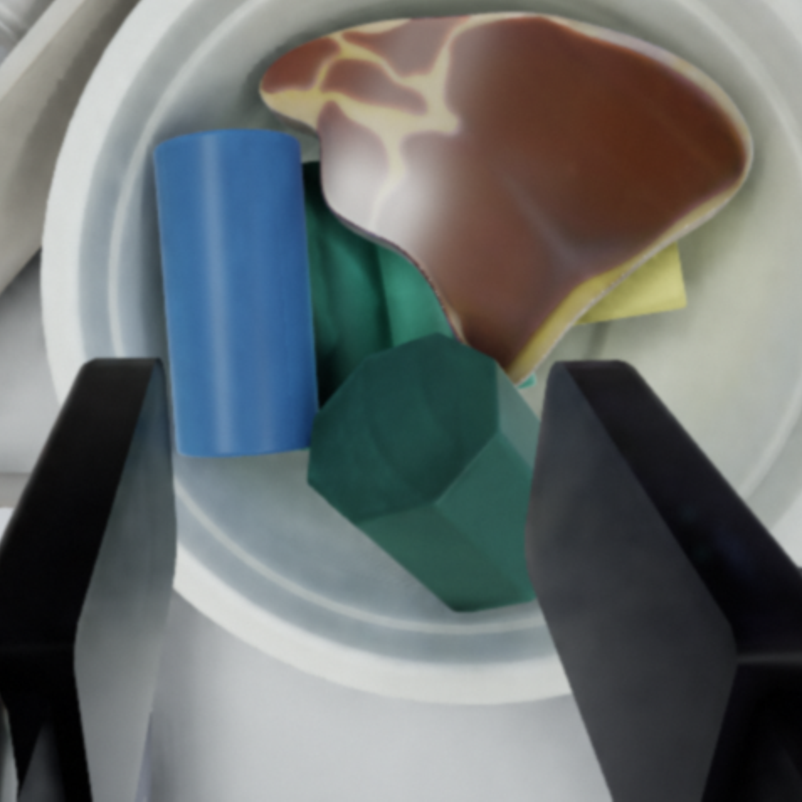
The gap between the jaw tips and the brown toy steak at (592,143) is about 0.112 m.
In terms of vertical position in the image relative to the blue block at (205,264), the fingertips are further down.
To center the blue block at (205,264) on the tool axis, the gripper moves 0.020 m left and 0.012 m down.
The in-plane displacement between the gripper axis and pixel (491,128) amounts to 0.034 m right and 0.009 m up.
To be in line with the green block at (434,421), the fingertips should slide 0.020 m right.
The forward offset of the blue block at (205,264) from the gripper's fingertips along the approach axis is 0.088 m.
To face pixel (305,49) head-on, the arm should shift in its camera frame up.
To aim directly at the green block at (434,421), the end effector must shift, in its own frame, down.
